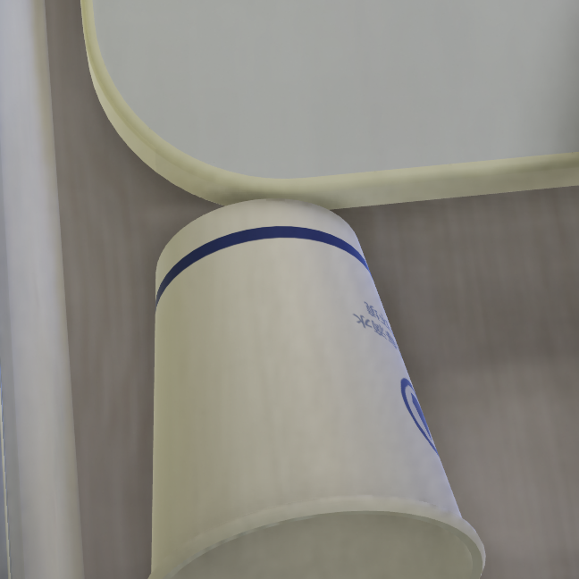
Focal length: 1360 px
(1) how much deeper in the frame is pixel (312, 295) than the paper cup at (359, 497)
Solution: about 3.9 centimetres
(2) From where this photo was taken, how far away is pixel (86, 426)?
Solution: about 35.8 centimetres
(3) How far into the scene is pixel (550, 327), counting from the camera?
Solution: about 37.4 centimetres
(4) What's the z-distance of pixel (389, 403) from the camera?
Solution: about 28.5 centimetres
